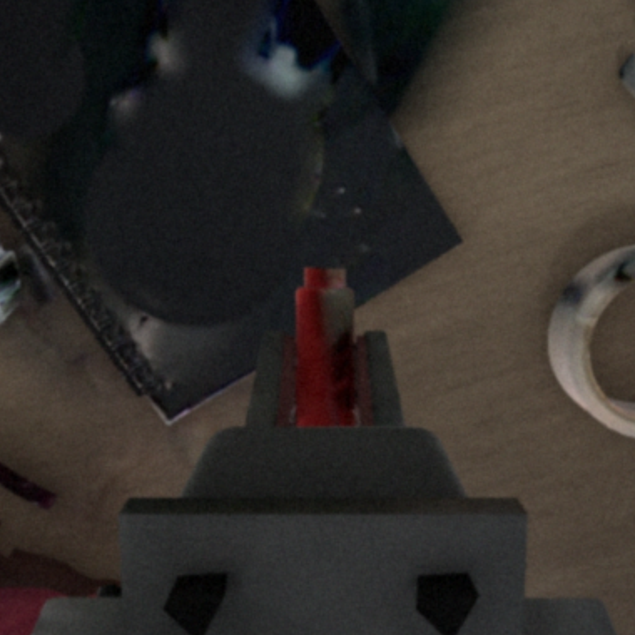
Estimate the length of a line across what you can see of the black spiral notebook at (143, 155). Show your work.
Actual size: about 19.0 cm
Edges: (20, 232), (337, 35)
Size in pixels = sqrt((337 - 20)^2 + (232 - 35)^2) = 373 px
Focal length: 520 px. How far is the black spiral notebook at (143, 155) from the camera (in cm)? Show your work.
Depth = focal length * actual size / size in pixels = 520 * 19.0 / 373 = 26.5 cm
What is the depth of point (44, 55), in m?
0.259
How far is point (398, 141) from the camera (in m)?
0.263
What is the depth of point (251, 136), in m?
0.263
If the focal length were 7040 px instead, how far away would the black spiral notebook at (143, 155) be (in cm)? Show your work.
Depth = focal length * actual size / size in pixels = 7040 * 19.0 / 373 = 358.6 cm
